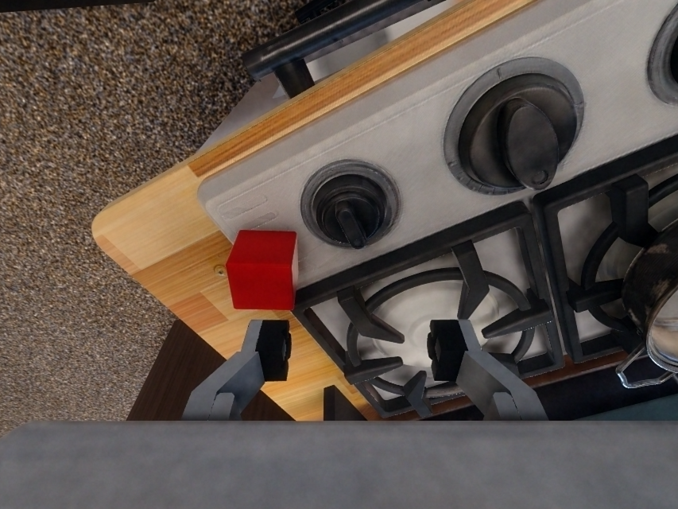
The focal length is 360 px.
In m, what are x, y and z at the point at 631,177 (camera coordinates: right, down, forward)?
(0.130, -0.034, 0.157)

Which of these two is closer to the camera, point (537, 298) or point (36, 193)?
point (537, 298)

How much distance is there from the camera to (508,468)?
0.09 m

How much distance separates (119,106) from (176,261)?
2.009 feet

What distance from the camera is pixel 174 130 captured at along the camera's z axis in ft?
2.27

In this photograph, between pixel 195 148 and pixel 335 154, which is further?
pixel 195 148

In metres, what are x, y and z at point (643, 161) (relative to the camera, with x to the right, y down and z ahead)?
(0.135, -0.041, 0.157)

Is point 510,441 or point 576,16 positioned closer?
point 510,441

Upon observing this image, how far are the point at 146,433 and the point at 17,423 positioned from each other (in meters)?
1.72

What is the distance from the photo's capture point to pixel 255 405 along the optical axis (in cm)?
62.3

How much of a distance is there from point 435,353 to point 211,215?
0.404 ft

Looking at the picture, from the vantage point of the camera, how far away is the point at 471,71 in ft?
0.47

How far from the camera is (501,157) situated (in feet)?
0.49

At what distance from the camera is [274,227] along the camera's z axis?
0.18 m

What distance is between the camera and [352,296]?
189 millimetres

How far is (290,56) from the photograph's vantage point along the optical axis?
7.50 inches

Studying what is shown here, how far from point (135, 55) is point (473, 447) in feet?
2.48
